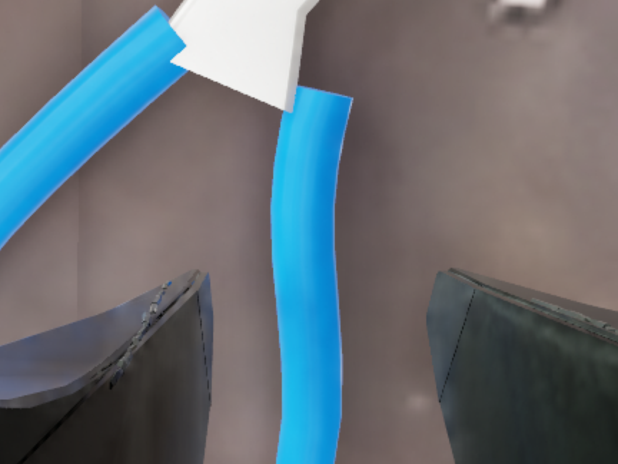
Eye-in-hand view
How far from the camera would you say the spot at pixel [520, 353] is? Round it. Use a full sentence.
The camera depth at the spot at pixel [520, 353] is 3 inches.
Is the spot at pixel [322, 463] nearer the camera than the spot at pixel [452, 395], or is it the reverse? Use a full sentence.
Comparing how far the spot at pixel [322, 463] and the spot at pixel [452, 395] are from the camera, the nearer is the spot at pixel [452, 395].
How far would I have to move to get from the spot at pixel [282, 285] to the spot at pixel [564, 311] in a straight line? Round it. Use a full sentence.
The estimated distance from the spot at pixel [564, 311] to the spot at pixel [282, 285] is 2 inches.
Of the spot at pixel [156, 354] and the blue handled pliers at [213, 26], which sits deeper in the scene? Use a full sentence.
In terms of distance to the camera, between the spot at pixel [156, 354] and the blue handled pliers at [213, 26] the larger belongs to the blue handled pliers at [213, 26].
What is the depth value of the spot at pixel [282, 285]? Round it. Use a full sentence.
The depth of the spot at pixel [282, 285] is 5 inches.
